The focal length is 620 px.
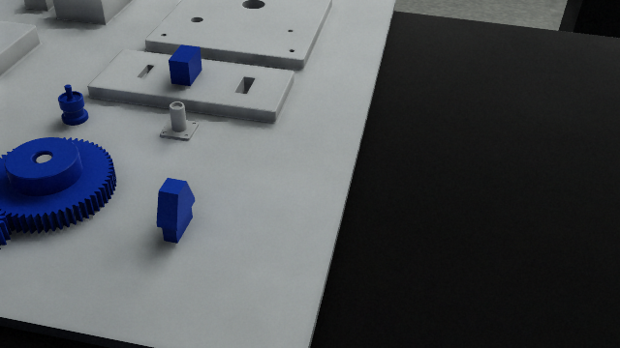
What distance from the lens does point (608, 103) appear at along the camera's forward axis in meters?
0.40

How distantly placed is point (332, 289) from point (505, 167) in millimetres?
133

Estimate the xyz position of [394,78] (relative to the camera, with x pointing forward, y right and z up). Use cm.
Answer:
(41.7, 5.7, 6.4)

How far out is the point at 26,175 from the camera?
283mm

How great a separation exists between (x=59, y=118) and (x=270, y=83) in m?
0.12

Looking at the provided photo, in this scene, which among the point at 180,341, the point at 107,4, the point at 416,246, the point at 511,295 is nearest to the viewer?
the point at 180,341

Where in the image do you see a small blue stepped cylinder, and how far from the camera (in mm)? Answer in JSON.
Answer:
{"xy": [71, 114], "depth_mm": 349}

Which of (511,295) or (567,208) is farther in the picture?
(567,208)

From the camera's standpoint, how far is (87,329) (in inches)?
9.56

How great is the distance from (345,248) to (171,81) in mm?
158

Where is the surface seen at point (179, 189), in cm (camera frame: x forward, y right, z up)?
(27.0, -5.7, -0.7)

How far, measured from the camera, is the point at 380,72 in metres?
0.42

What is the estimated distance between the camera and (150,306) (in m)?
0.25

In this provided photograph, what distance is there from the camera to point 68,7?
1.482 feet

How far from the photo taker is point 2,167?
0.998 feet

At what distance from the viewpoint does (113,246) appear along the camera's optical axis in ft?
0.91

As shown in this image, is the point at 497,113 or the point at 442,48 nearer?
the point at 497,113

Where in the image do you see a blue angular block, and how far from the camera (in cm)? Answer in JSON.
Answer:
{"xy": [170, 211], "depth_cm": 27.1}

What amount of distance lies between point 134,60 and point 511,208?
0.25 meters
